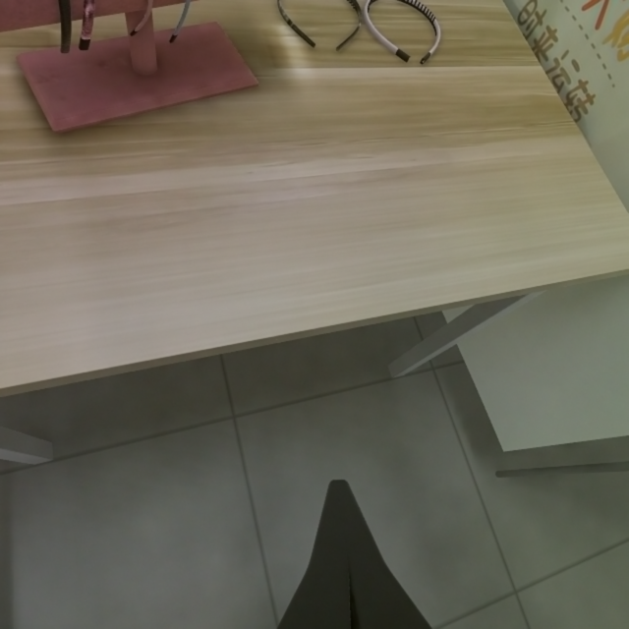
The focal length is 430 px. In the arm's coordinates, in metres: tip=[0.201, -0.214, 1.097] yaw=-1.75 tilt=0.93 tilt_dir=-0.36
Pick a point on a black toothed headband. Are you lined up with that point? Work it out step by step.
Black toothed headband: at (67, 17)
Spot straight below the gripper: (221, 492)
Error right in the picture: about -0.179 m
Error up in the picture: about 0.357 m
Picture right, in the arm's axes = (cos(yaw), sin(yaw)) = (cos(-1.75), sin(-1.75)) = (-0.178, -0.984)
Picture up, in the arm's axes = (-sin(yaw), cos(yaw)) = (0.984, -0.178)
Move = error right * picture right + error up * picture up = -0.179 * (-0.178, -0.984) + 0.357 * (0.984, -0.178) = (0.383, 0.113) m
Goal = tip + move = (0.201, -0.214) + (0.383, 0.113) = (0.584, -0.101) m
Length of the move = sqrt(0.383^2 + 0.113^2) = 0.399 m
Lined up (within 0.02 m)? 0.399 >= 0.02, so no
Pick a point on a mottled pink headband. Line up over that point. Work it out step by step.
Mottled pink headband: at (86, 27)
Spot straight below the gripper: (221, 492)
Error right in the picture: about -0.171 m
Error up in the picture: about 0.370 m
Picture right, in the arm's axes = (cos(yaw), sin(yaw)) = (cos(-1.75), sin(-1.75)) = (-0.178, -0.984)
Picture up, in the arm's axes = (-sin(yaw), cos(yaw)) = (0.984, -0.178)
Move = error right * picture right + error up * picture up = -0.171 * (-0.178, -0.984) + 0.370 * (0.984, -0.178) = (0.395, 0.102) m
Goal = tip + move = (0.201, -0.214) + (0.395, 0.102) = (0.596, -0.112) m
Length of the move = sqrt(0.395^2 + 0.102^2) = 0.408 m
Lined up before the move (within 0.02 m)? 0.408 >= 0.02, so no
